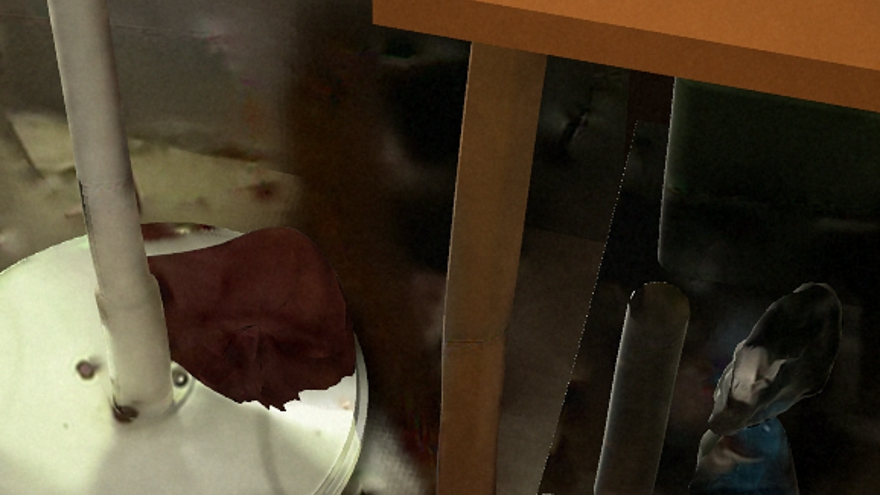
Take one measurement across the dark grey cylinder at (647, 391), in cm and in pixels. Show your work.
Actual size ≈ 3.8 cm
Endpoints: (612, 384), (672, 396)
Size in pixels = √((672 - 612)² + (396 - 384)²) = 61 px
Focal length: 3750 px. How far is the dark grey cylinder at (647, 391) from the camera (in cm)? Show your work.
Distance from the camera = focal length × actual size / size in pixels = 3750 × 3.8 / 61 = 233.6 cm
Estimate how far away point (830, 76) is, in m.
1.898
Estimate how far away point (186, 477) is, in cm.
273.2
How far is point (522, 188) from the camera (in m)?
2.158
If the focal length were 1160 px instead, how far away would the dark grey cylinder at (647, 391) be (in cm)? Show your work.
Distance from the camera = focal length × actual size / size in pixels = 1160 × 3.8 / 61 = 72.3 cm
